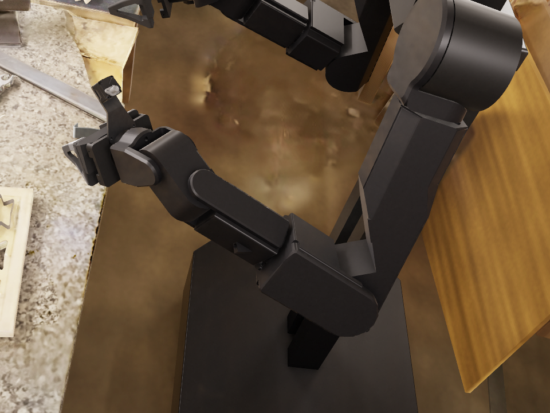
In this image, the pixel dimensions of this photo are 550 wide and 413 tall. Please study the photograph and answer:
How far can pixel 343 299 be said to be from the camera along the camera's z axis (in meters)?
0.922

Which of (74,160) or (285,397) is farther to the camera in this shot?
(285,397)

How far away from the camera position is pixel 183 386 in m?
1.646

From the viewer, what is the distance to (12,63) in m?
1.151

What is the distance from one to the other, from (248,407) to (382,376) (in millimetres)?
372

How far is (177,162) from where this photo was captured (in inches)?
34.48

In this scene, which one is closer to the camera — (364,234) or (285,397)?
(364,234)

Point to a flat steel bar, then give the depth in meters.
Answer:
(90,102), 1.138 meters

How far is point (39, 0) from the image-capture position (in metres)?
1.272

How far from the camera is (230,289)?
184.7 cm

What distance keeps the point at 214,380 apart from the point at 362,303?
845 millimetres

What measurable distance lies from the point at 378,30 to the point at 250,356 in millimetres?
883

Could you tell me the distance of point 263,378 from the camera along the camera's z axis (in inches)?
67.25

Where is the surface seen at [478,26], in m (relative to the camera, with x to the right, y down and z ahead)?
(0.227, -0.201, 0.769)

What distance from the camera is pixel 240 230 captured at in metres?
0.891

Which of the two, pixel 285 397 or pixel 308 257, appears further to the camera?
pixel 285 397

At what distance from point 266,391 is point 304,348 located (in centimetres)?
14.4

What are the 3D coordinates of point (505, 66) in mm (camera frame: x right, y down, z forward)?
(261, -158, 781)
